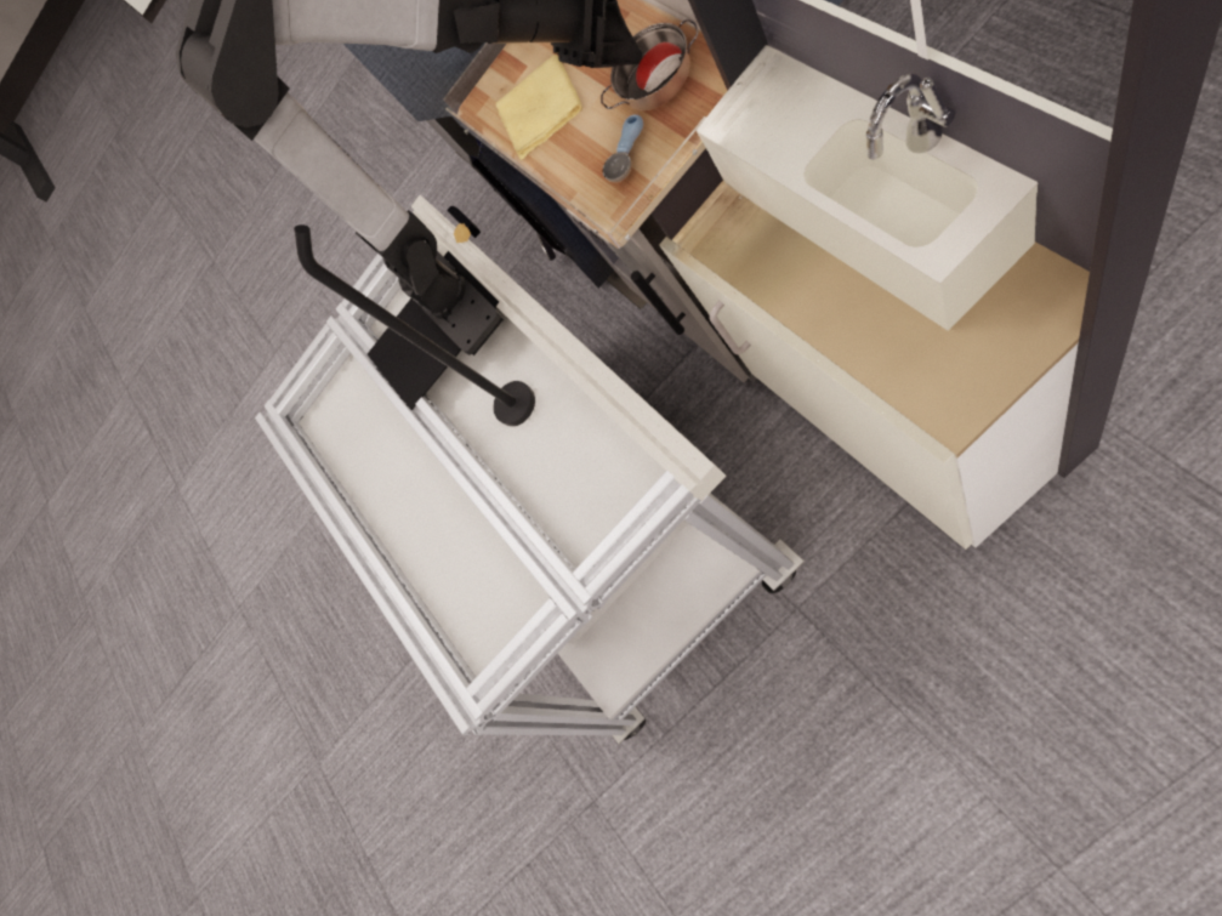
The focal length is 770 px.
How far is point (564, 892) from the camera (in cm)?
139.4
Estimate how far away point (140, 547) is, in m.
2.268
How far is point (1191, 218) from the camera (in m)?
1.104
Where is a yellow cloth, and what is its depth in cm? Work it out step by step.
Position in the image: (526, 127)
Edges: (507, 133), (570, 80)
Size in pixels = √((570 − 507)² + (133 − 80)²) = 82 px
True size ≈ 10.6 cm
Distance = focal length × true size ÷ size in pixels = 770 × 10.6 ÷ 82 = 99.5 cm
